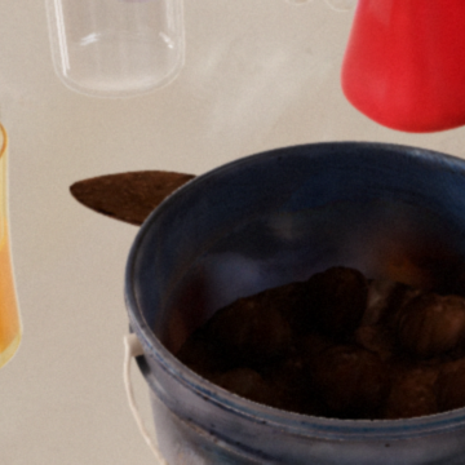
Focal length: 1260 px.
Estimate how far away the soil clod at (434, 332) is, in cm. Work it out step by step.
Real size: about 2.6 cm
Edges: (434, 293), (434, 357)
Size in the image = 357 - 293 = 64 px
Distance = focal length * real size / size in the image = 1260 * 2.6 / 64 = 51.2 cm
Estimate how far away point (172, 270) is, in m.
0.495
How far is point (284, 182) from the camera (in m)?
0.517
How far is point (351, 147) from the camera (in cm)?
51.2
